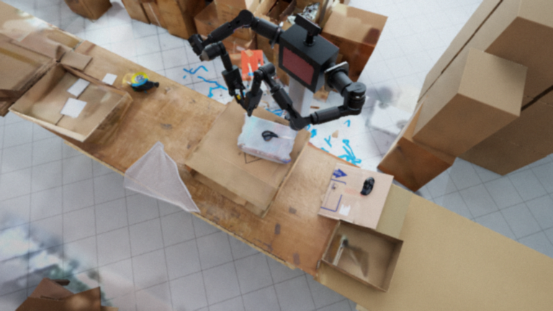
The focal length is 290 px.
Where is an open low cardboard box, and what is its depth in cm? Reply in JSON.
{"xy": [47, 97], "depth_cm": 225.6}
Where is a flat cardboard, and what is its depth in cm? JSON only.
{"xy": [343, 205], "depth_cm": 191.6}
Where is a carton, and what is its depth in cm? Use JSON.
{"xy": [494, 104], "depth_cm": 180.2}
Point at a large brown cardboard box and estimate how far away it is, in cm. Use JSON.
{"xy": [228, 164], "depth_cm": 176.2}
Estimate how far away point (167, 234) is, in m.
2.736
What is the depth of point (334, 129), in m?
3.232
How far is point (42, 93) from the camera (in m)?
2.257
